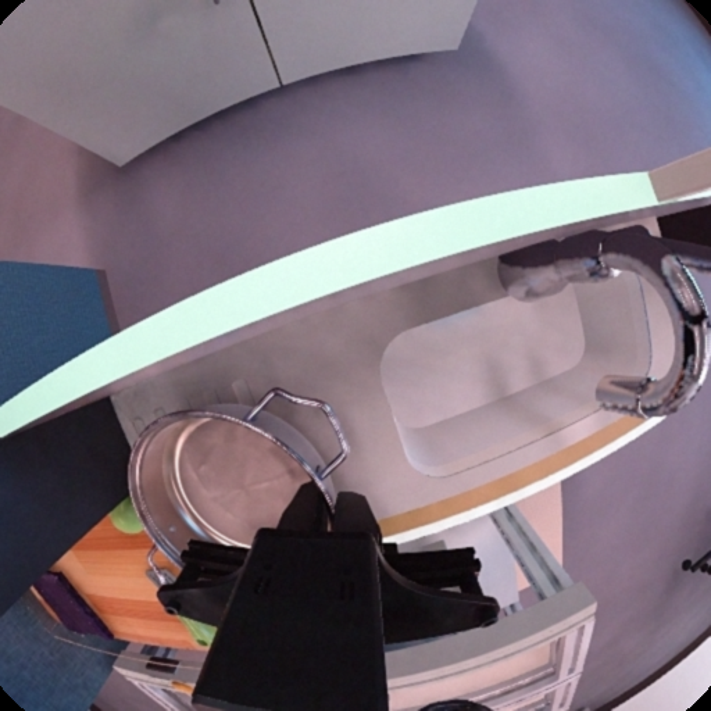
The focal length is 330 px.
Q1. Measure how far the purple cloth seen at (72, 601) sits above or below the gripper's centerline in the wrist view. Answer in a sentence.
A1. The vertical component of the purple cloth's offset from the gripper axis, in the wrist image, is 8.1 in down.

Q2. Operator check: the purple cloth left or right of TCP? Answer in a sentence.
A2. Relative to my fingers, the purple cloth is on my left.

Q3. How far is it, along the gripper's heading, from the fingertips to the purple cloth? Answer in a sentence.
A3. The approach-axis offset between the TCP and the purple cloth is 1.2 in.

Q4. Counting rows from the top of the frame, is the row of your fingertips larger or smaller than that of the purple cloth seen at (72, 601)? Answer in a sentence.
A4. The row number is smaller for the fingertips.

